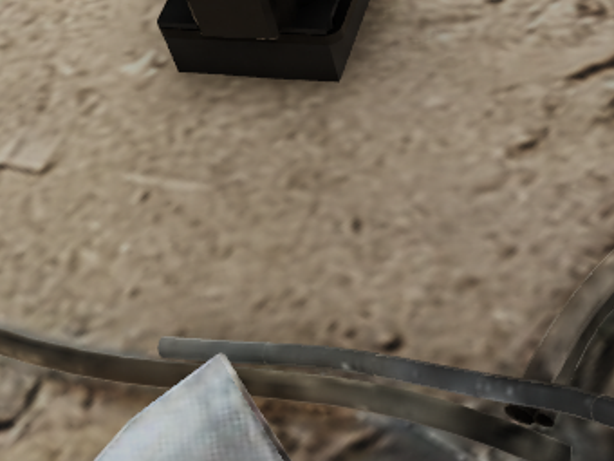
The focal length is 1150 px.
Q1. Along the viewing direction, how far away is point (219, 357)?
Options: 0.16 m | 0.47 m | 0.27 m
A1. 0.27 m

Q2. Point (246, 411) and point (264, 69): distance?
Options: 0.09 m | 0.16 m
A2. 0.16 m

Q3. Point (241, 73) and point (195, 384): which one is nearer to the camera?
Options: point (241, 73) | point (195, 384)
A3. point (195, 384)

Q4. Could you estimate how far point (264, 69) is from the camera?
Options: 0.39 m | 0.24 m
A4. 0.39 m

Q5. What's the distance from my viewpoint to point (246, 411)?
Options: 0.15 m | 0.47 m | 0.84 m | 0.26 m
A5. 0.26 m

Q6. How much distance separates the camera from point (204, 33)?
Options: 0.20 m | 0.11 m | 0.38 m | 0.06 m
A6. 0.38 m

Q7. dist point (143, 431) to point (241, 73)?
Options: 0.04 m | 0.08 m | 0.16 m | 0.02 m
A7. 0.16 m

